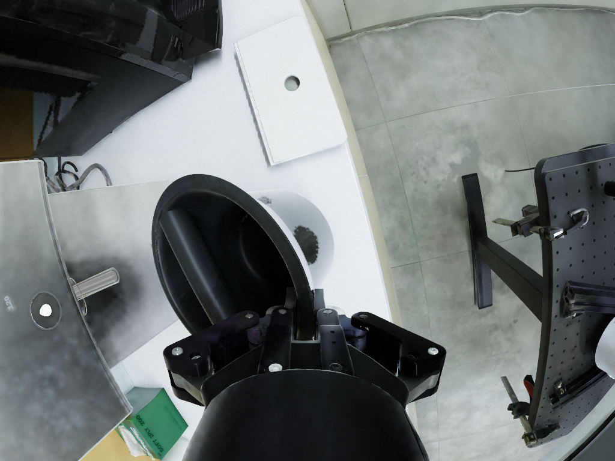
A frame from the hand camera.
how far away is point (x=501, y=82) from the camera in this shot
No need to be exact. Spell it out.
Ninety-four centimetres
Range to the thin rectangular plate at (x=245, y=74)? No need to be exact. Spell it out.
Thirty-two centimetres
What's the depth to point (x=434, y=415)? No need to be exact. Spell it out.
One hundred twenty-nine centimetres
closest to cam between point (x=540, y=420) and point (x=490, y=68)?
Point (x=540, y=420)
